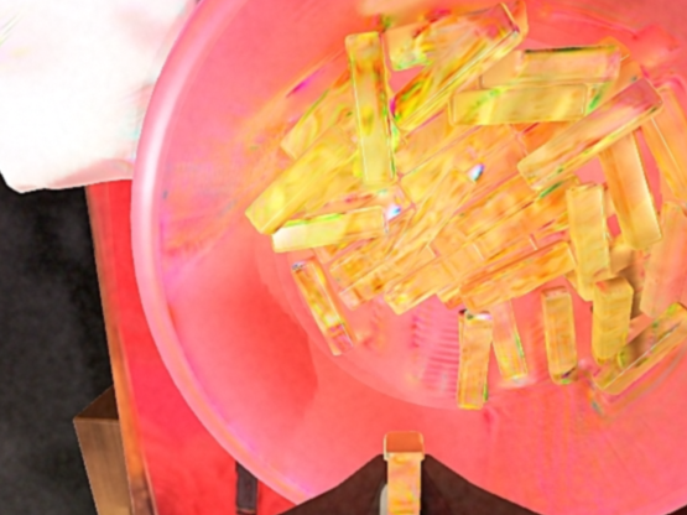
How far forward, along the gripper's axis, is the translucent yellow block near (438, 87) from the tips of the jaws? 0.4in
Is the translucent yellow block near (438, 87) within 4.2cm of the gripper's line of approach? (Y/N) N
